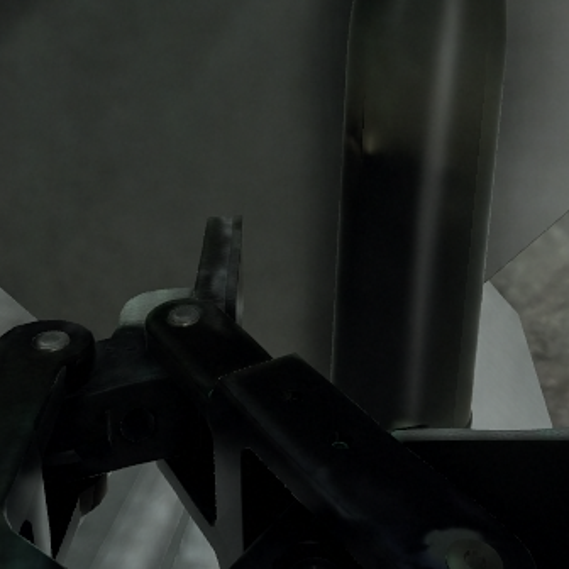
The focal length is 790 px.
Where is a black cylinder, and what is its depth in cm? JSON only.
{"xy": [397, 376], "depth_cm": 20.2}
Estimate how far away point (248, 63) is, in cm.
22.4
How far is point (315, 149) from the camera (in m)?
0.23
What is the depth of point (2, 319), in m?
0.58
